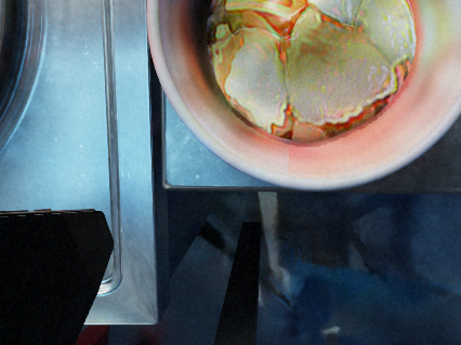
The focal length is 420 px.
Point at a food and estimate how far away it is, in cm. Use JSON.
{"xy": [257, 64], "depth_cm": 23.3}
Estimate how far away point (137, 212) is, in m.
0.411
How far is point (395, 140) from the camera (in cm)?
22.4
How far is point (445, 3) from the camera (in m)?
0.222
